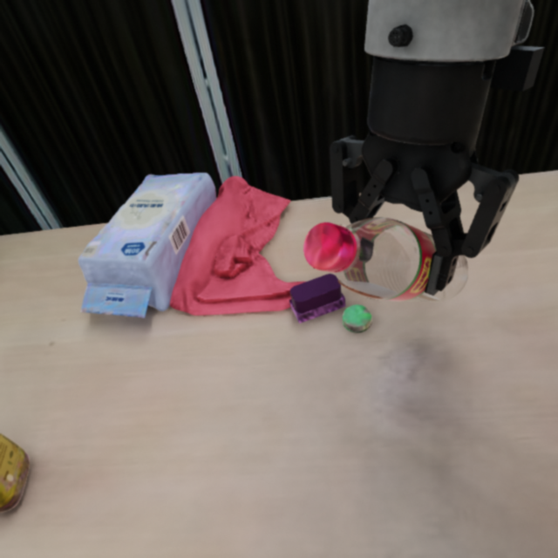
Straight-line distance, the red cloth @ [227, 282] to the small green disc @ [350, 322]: 181 mm.
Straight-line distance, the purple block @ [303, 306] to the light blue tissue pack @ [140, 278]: 217 mm.
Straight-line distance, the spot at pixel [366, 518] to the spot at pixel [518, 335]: 259 mm.
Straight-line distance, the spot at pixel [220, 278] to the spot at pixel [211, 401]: 182 mm.
